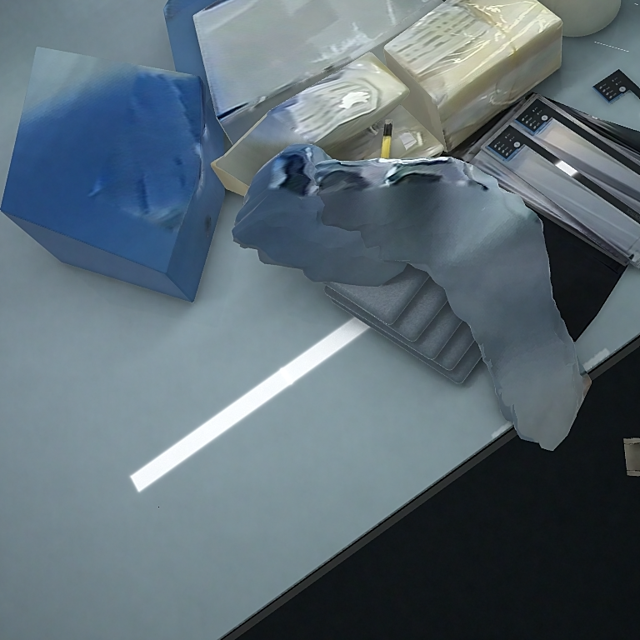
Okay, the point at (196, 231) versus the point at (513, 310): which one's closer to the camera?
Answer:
the point at (513, 310)
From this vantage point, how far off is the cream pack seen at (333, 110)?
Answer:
roughly 1045 millimetres
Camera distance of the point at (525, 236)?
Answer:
roughly 927 millimetres
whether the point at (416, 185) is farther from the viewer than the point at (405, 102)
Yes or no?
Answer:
no
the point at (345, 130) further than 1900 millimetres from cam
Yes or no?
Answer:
no
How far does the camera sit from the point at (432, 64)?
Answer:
roughly 1064 millimetres
